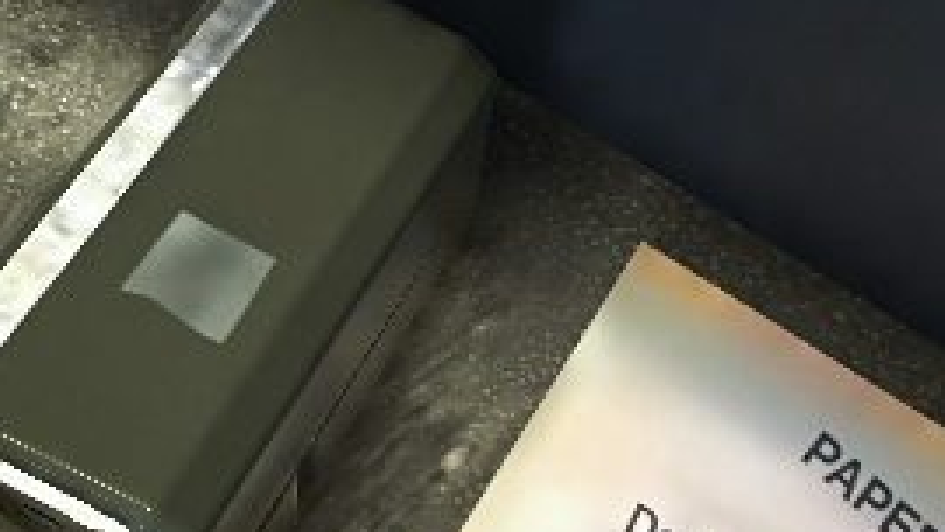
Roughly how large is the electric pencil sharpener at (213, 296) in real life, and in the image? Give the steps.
Real span ~ 15.7 cm
Opposite edges: (22, 527), (439, 24)
Apparent span = sqrt((439 - 22)**2 + (527 - 24)**2) = 653 px
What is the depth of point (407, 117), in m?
0.320
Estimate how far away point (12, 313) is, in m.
0.280
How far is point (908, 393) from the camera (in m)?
0.404
